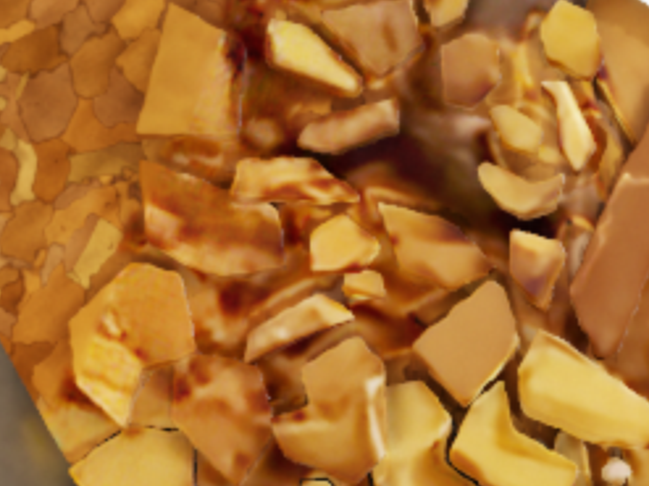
What's the camera depth reading for the surface at [127, 261]? Give it in metres.
0.908 m

From this vantage point, how far off is the surface at [282, 447]? Give it in metres.
0.878 m

Let me know the depth of the surface at [303, 308]. Give it in metres.
0.886 m

Find the distance between the surface at [637, 30] and the camera. Give it in metres.
0.895 m

